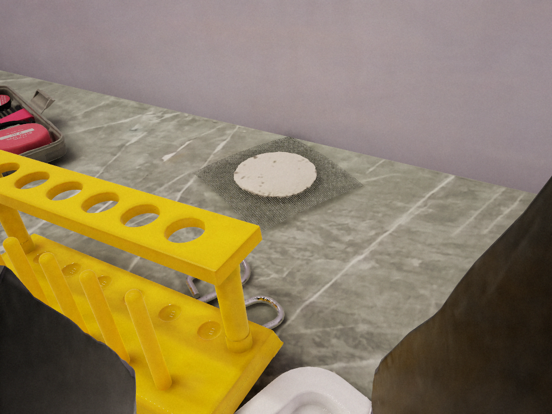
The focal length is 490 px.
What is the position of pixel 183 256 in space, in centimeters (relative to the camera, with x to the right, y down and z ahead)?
(-4.5, 2.4, 23.7)

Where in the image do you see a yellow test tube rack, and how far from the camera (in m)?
[144, 332], 0.240 m

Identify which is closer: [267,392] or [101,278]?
[267,392]

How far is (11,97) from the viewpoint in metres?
0.625

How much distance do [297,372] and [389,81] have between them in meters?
0.284

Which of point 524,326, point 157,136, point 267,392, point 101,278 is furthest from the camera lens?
point 157,136

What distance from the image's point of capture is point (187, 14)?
0.519 m

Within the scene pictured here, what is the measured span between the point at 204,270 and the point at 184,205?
0.187ft

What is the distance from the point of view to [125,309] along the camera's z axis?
319 millimetres

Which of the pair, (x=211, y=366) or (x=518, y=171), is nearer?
(x=211, y=366)

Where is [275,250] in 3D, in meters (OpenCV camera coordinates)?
(0.000, 0.035, 0.396)

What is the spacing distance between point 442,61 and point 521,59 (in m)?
0.061

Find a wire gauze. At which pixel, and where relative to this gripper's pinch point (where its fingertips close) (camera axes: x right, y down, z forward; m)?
(284, 183), offset (0.013, -0.052, 0.355)

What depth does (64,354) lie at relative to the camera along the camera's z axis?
0.225 feet

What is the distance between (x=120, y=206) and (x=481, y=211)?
0.305m

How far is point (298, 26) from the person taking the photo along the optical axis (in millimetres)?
465

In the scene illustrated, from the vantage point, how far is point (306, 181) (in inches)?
18.02

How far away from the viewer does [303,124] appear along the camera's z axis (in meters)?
0.525

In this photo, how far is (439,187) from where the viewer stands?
0.456m
